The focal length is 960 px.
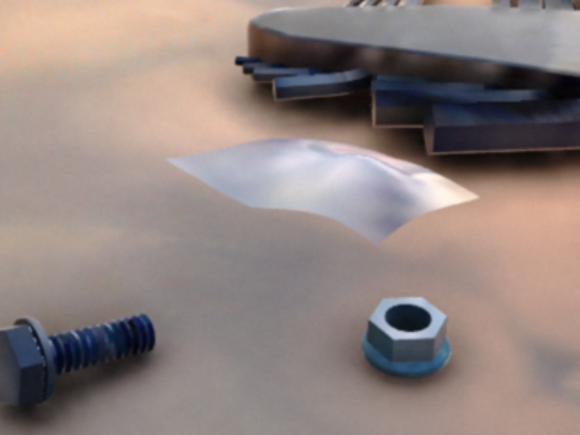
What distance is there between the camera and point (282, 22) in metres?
0.222

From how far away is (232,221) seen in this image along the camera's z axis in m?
0.174

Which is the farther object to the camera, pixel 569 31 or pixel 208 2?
pixel 208 2

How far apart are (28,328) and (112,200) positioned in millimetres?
57

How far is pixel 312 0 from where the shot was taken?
0.285 meters

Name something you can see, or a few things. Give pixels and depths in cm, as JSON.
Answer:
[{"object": "translucent plastic scrap", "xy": [384, 202], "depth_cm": 16.8}, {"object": "bolt", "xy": [35, 369], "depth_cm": 12.5}, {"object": "silver nut", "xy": [419, 337], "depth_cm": 13.4}]

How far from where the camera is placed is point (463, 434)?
0.127 m

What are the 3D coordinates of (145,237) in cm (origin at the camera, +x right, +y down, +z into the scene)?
(-2.5, 0.3, 17.0)

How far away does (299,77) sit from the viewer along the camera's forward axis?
0.677 feet

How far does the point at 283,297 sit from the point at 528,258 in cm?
4.3

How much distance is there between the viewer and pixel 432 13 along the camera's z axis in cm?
22.8

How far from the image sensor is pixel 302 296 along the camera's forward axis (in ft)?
0.505

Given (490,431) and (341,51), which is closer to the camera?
(490,431)

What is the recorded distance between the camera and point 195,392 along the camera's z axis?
5.28 inches

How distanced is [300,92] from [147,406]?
94mm

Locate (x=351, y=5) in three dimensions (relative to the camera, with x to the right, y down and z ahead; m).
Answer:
(0.017, -0.057, 0.258)

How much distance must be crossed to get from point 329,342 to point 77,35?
0.148 meters

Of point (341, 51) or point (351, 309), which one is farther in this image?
point (341, 51)
